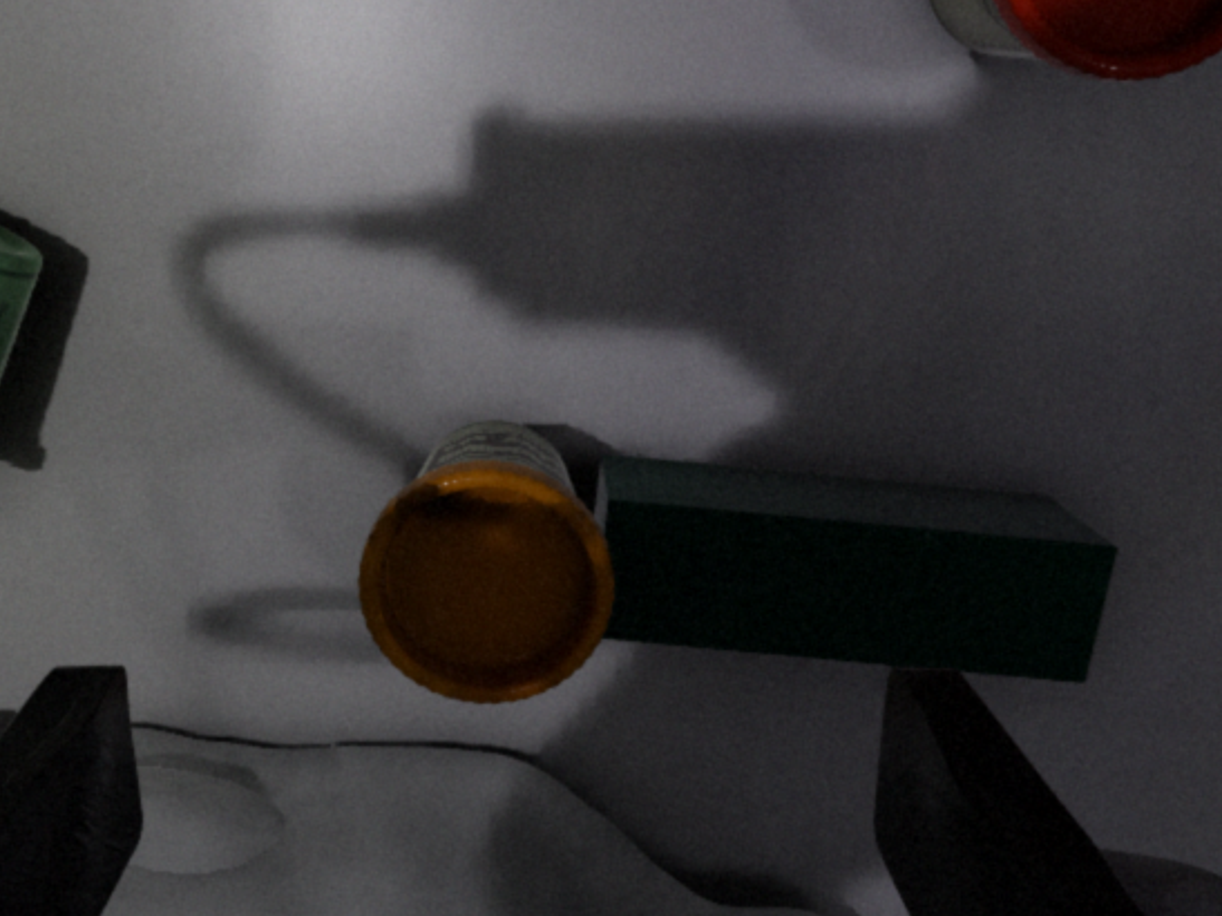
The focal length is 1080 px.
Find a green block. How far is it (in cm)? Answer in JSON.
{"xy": [919, 588], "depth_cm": 23.7}
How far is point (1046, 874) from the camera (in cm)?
8.3
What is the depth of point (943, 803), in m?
0.097
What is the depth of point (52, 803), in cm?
9.6
